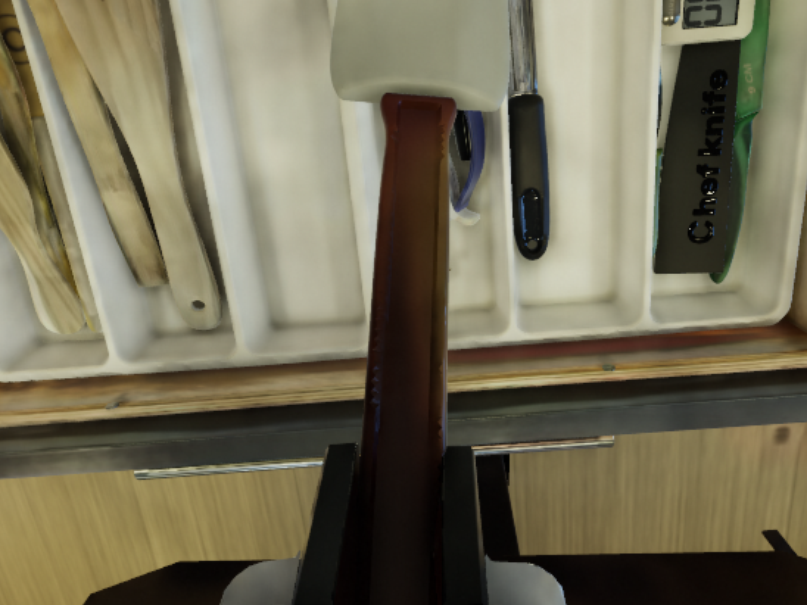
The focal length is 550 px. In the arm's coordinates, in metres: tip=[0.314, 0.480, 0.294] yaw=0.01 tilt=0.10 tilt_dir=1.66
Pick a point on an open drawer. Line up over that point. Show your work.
Open drawer: pixel (744, 393)
Spot straight below the gripper: (423, 218)
Gap right in the picture ≈ 0.192 m
Gap up in the picture ≈ -0.087 m
Picture right, in the arm's axes = (cos(yaw), sin(yaw)) = (cos(0.01), sin(0.01)) = (1.000, 0.010)
Picture up, in the arm's axes = (-sin(yaw), cos(yaw)) = (-0.010, 1.000)
Move = gap right × picture right + gap up × picture up = 0.192 × (1.000, 0.010) + (-0.087) × (-0.010, 1.000) = (0.193, -0.085) m
New position = tip + move = (0.314, 0.480) + (0.193, -0.085) = (0.507, 0.395) m
Distance to move = √(0.193² + (-0.085)²) = 0.211 m
Lined up already (within 0.02 m)? 0.211 ≥ 0.02, so no
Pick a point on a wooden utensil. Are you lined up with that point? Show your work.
Wooden utensil: pixel (115, 171)
Spot straight below the gripper: (423, 218)
Gap right in the picture ≈ -0.206 m
Gap up in the picture ≈ 0.034 m
Picture right, in the arm's axes = (cos(yaw), sin(yaw)) = (cos(0.01), sin(0.01)) = (1.000, 0.010)
Picture up, in the arm's axes = (-sin(yaw), cos(yaw)) = (-0.010, 1.000)
Move = gap right × picture right + gap up × picture up = -0.206 × (1.000, 0.010) + 0.034 × (-0.010, 1.000) = (-0.206, 0.032) m
New position = tip + move = (0.314, 0.480) + (-0.206, 0.032) = (0.108, 0.512) m
Distance to move = √((-0.206)² + 0.032²) = 0.208 m
Lined up (within 0.02 m)? 0.208 ≥ 0.02, so no
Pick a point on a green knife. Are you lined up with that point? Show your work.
Green knife: pixel (737, 205)
Spot straight below the gripper: (423, 218)
Gap right in the picture ≈ 0.221 m
Gap up in the picture ≈ 0.009 m
Picture right, in the arm's axes = (cos(yaw), sin(yaw)) = (cos(0.01), sin(0.01)) = (1.000, 0.010)
Picture up, in the arm's axes = (-sin(yaw), cos(yaw)) = (-0.010, 1.000)
Move = gap right × picture right + gap up × picture up = 0.221 × (1.000, 0.010) + 0.009 × (-0.010, 1.000) = (0.221, 0.011) m
New position = tip + move = (0.314, 0.480) + (0.221, 0.011) = (0.535, 0.491) m
Distance to move = √(0.221² + 0.011²) = 0.221 m
Lined up (within 0.02 m)? 0.221 ≥ 0.02, so no
